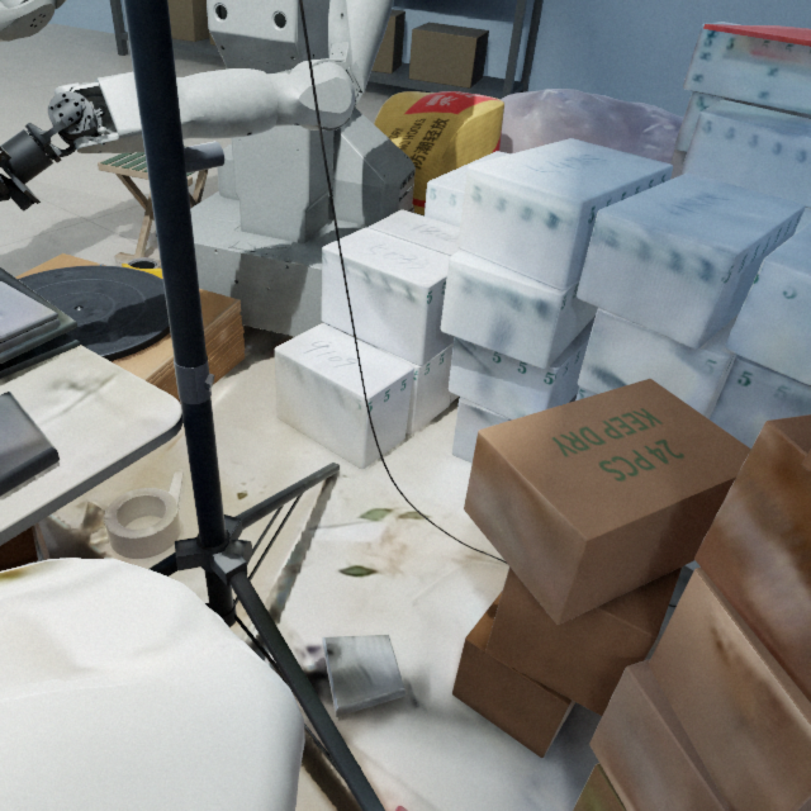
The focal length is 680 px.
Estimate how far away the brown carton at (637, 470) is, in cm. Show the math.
Actual span: about 29.3 cm
Edge pixels: (489, 541), (724, 430)
Span in the image = sqrt((724 - 489)^2 + (541 - 430)^2) = 260 px
Distance from the camera = focal length * actual span / span in the image = 680 * 29.3 / 260 = 76.6 cm
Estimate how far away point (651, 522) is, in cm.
66.9
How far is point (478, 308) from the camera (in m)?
1.167
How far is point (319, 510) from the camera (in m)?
1.256
